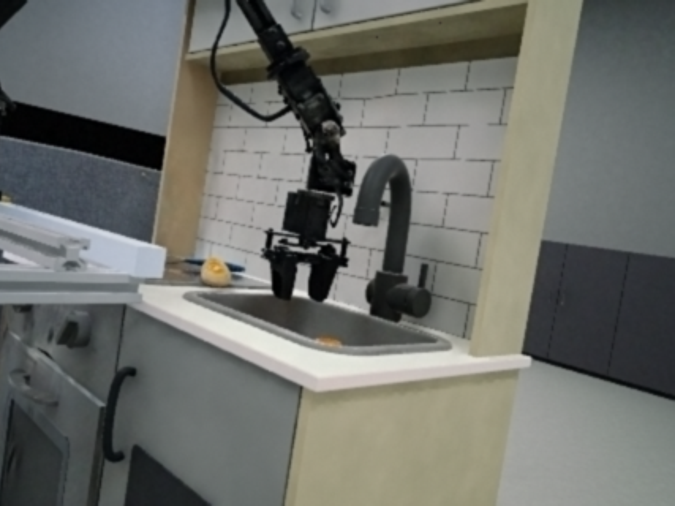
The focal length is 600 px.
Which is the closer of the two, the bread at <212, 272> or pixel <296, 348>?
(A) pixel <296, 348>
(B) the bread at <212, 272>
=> (A) pixel <296, 348>
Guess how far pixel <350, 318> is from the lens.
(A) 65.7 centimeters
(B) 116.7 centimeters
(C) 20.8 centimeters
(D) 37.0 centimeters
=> (A) 65.7 centimeters
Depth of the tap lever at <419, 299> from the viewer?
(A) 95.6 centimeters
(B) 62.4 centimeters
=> (B) 62.4 centimeters
